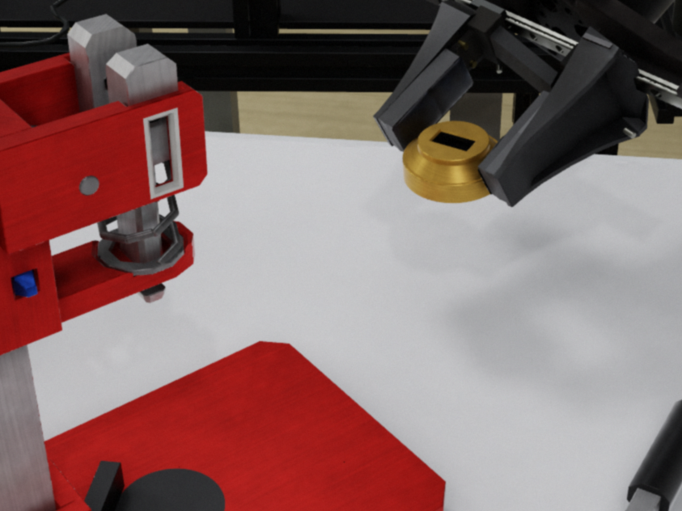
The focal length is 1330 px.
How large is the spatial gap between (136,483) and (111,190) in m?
0.159

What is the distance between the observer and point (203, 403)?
0.532m

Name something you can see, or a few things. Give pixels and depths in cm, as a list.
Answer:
- spring [173, 255]: 41.5 cm
- bell [430, 168]: 54.5 cm
- lever [655, 491]: 48.2 cm

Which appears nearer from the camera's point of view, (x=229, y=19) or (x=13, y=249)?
(x=13, y=249)

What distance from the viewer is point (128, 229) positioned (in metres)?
0.413

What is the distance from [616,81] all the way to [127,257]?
0.225 meters

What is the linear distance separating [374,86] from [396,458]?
0.450 m

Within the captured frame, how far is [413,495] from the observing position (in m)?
0.489

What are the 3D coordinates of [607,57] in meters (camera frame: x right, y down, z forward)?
(0.103, -0.077, 0.515)

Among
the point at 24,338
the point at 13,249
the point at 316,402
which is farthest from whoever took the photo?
the point at 316,402

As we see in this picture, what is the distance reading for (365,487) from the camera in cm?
49.3

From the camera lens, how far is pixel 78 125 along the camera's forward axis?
1.181 ft

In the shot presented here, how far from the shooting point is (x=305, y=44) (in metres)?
0.917

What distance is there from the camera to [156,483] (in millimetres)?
497

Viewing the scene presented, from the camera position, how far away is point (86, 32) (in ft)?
1.260

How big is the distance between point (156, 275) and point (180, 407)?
0.419 feet

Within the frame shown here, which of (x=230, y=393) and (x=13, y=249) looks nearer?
(x=13, y=249)

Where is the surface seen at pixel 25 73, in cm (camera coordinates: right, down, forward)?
(-9.1, -5.2, 38.5)
